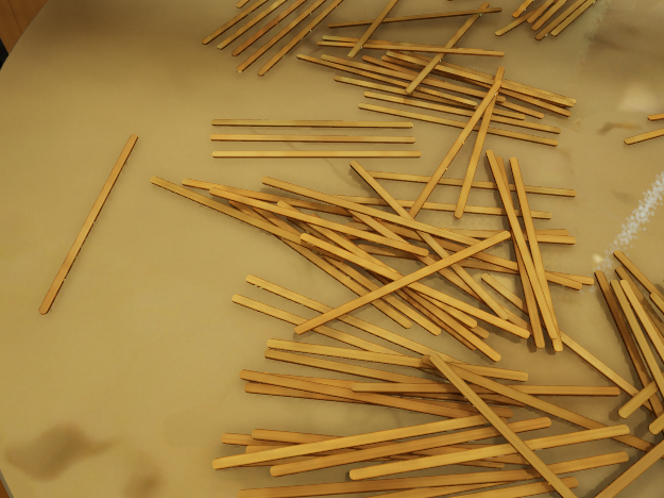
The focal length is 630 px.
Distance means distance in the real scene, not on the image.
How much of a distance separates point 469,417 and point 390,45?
0.273 meters

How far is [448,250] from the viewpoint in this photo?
0.355m

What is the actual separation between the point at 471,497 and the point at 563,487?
0.041 meters

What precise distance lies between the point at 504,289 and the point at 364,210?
0.293 ft

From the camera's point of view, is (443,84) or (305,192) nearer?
(305,192)

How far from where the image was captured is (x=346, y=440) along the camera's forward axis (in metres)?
0.289

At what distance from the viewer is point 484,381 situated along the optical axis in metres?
0.306

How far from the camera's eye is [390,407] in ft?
1.005

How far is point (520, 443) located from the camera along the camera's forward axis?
286 mm

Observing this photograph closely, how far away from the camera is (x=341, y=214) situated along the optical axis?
0.372 m

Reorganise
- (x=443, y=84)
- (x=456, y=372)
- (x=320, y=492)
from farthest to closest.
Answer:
(x=443, y=84), (x=456, y=372), (x=320, y=492)

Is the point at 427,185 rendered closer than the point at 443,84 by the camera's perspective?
Yes

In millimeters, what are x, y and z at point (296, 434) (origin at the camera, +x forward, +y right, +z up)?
(293, -16, -87)

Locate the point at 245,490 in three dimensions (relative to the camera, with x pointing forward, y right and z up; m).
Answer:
(0.286, -0.039, -0.109)

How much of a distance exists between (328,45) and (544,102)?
0.515ft

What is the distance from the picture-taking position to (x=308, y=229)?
1.190 feet

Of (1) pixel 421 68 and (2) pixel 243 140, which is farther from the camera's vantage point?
(1) pixel 421 68

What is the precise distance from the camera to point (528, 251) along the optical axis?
349mm

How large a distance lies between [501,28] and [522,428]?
1.006 ft

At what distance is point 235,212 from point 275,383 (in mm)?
110

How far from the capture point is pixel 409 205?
14.79 inches

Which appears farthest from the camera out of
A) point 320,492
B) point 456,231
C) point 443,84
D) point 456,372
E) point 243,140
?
point 443,84

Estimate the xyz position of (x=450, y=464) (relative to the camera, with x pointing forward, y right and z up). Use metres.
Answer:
(0.284, 0.054, -0.097)
